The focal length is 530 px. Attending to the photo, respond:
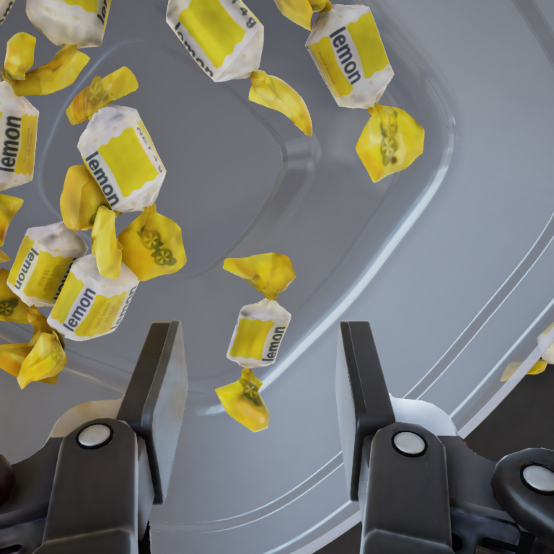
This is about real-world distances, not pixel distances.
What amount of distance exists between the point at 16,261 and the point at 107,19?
62mm

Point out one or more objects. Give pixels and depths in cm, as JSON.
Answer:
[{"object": "sweet", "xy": [274, 277], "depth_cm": 14.9}]

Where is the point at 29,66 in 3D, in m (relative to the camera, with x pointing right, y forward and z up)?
(-0.053, 0.115, 0.045)

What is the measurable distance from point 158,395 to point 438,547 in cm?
5.6

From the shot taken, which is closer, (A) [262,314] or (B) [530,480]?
(B) [530,480]

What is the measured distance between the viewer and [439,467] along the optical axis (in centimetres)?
8.2

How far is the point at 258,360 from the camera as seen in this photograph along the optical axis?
0.517 feet

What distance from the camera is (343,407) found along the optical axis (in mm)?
117

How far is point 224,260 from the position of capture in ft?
0.502

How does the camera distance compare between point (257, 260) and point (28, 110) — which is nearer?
point (28, 110)

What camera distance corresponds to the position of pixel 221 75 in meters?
0.120

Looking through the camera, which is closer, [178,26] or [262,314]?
[178,26]

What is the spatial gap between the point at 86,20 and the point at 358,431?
0.103m

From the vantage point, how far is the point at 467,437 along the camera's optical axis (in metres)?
0.208

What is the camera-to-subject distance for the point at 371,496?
78 mm

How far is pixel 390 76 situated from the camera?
13.0cm

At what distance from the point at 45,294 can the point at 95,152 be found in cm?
4.0

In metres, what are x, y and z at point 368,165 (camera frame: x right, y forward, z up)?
(0.024, 0.138, 0.029)
